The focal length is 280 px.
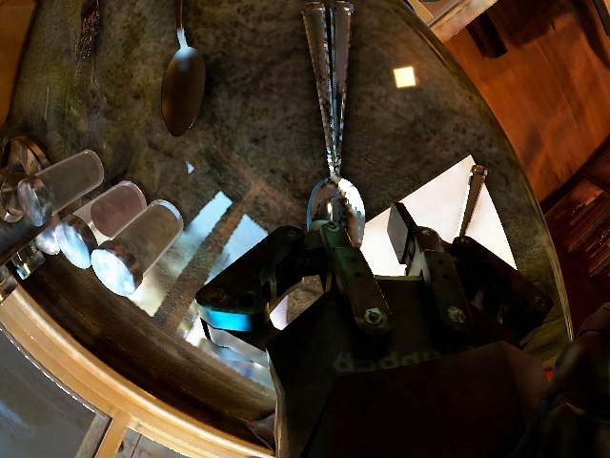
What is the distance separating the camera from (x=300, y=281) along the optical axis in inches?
4.96

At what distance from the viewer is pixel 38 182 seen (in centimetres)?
14.7

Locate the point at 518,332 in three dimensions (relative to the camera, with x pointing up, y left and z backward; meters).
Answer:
(-0.038, -0.079, -0.075)

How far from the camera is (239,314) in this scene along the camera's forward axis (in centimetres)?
7.6

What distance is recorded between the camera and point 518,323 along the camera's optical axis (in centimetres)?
7.5

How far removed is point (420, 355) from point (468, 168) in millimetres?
176

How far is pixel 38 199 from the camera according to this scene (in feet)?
0.475

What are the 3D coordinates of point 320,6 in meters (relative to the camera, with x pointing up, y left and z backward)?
(0.149, -0.011, -0.142)

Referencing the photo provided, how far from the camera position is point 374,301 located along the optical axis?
0.077 meters

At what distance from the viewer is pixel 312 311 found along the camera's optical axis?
0.084 meters

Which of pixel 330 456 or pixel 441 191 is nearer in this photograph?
pixel 330 456

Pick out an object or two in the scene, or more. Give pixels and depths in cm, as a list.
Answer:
- silver spoon (354, 205): 20.6 cm
- shaker jar (159, 218): 21.3 cm

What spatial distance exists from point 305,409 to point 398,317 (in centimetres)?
4.5

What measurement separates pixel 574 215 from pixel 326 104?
1376mm

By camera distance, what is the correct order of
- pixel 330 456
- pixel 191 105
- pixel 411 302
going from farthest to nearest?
pixel 191 105 → pixel 411 302 → pixel 330 456

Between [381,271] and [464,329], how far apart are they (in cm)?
18.3

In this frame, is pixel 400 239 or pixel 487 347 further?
pixel 400 239

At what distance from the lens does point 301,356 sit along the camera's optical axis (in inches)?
2.66
